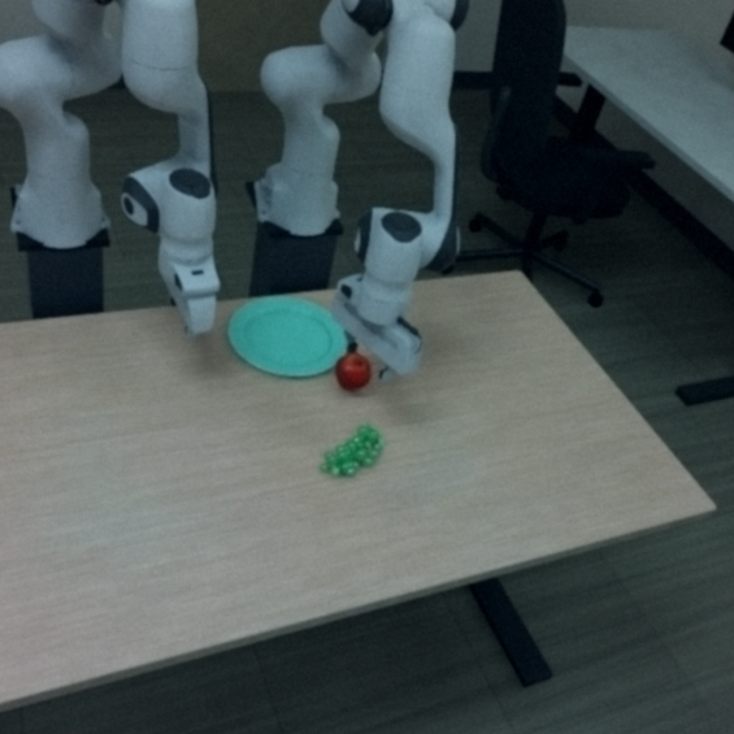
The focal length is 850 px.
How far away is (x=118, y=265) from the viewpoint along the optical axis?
2911mm

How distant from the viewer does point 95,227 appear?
5.548ft

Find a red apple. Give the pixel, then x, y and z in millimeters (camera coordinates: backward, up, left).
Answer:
(351, 378), at (-1625, -22, 30)

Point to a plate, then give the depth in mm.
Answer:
(295, 350), 1725 mm

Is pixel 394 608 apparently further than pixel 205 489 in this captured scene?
Yes

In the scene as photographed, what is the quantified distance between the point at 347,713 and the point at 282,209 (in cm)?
111.4

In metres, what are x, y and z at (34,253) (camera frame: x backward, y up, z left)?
(-1.642, 0.218, 0.640)

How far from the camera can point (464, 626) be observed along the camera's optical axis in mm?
2122

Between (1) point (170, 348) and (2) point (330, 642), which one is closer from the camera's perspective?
(1) point (170, 348)

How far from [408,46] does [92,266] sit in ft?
2.59

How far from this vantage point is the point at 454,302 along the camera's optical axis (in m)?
1.96

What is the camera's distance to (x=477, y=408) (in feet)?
5.60

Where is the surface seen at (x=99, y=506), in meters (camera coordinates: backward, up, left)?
(-1.369, -0.222, 0.427)

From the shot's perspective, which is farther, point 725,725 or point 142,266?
point 142,266

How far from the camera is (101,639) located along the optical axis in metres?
1.21

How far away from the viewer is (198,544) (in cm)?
135.0

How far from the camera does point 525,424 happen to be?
169.9cm

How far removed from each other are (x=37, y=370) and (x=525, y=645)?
129.6 centimetres

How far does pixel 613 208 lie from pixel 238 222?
1.37m
